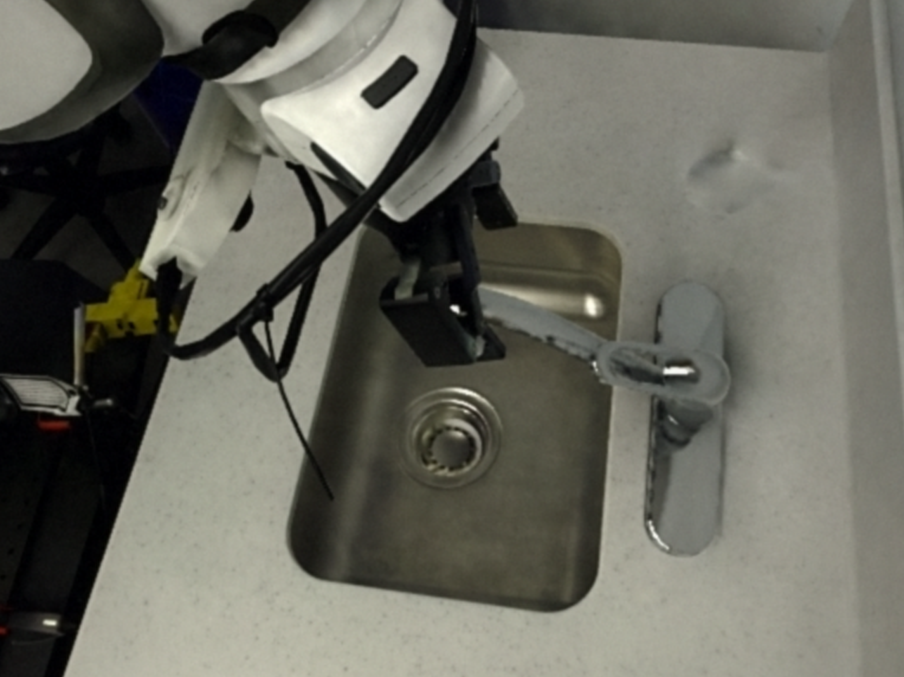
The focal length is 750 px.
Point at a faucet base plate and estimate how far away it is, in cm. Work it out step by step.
Location: (684, 509)
Edges: (678, 557), (686, 427)
Size in the image = √((686 - 678)² + (557 - 427)²) = 130 px
Real size ≈ 10.9 cm
Distance from the camera = focal length · real size / size in the image = 750 · 10.9 / 130 = 62.9 cm
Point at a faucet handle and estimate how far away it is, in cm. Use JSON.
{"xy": [710, 380], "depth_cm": 56.8}
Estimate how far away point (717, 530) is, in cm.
62.5
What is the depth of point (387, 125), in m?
0.256
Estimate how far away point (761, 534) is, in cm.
62.2
